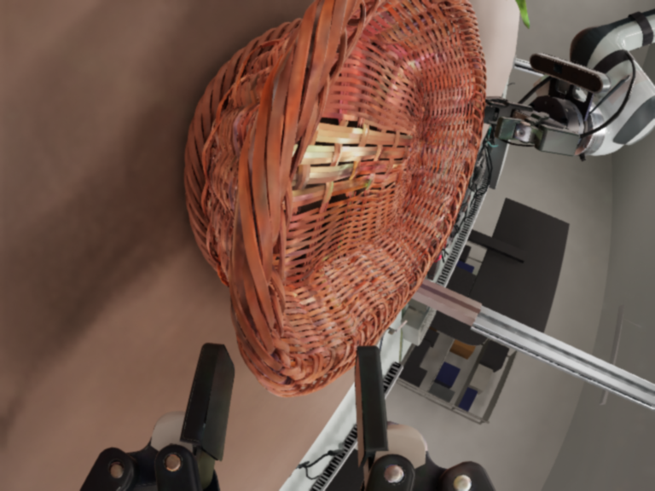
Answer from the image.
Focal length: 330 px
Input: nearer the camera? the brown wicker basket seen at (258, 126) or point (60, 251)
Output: The brown wicker basket seen at (258, 126).
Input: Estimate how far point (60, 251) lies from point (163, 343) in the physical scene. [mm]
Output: About 78 millimeters.
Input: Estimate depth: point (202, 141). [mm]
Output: About 120 millimeters.
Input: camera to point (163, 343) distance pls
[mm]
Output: About 152 millimeters.
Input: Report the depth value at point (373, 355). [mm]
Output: About 101 millimeters.
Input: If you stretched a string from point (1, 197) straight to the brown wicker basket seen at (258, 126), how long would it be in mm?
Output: About 87 millimeters.
